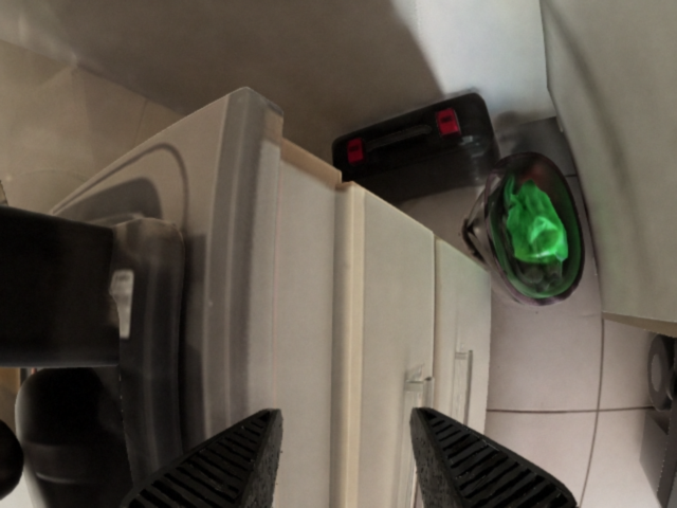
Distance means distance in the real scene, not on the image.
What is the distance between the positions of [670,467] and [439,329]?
1.881 feet

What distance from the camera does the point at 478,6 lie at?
0.447 meters

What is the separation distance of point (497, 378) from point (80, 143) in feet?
3.397

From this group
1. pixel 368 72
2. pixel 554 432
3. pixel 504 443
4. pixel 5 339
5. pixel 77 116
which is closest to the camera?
pixel 5 339

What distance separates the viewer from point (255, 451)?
74mm

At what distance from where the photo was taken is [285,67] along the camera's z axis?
23.28 inches

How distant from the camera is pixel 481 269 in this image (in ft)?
1.952

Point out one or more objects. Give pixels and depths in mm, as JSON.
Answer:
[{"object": "flat panel", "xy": [635, 320], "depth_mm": 342}]

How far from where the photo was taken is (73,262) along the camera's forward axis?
11.1cm

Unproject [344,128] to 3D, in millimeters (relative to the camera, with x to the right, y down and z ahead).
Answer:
(14, -310, 835)

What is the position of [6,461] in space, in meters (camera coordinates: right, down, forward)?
(-0.160, 0.100, 0.094)

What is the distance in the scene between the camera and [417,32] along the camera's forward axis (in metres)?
0.517

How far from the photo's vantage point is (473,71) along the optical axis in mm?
620

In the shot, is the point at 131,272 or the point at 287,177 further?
the point at 287,177

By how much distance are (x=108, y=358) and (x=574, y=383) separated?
35.82 inches

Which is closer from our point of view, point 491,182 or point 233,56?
point 233,56

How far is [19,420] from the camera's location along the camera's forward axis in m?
0.115

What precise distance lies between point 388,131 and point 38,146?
2.310 feet
